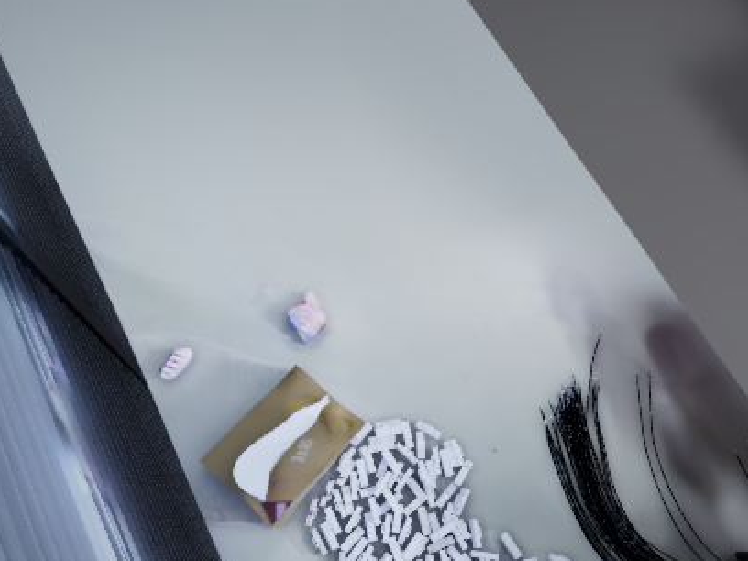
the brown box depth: 68.6 centimeters.
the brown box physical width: 12.8 centimeters.
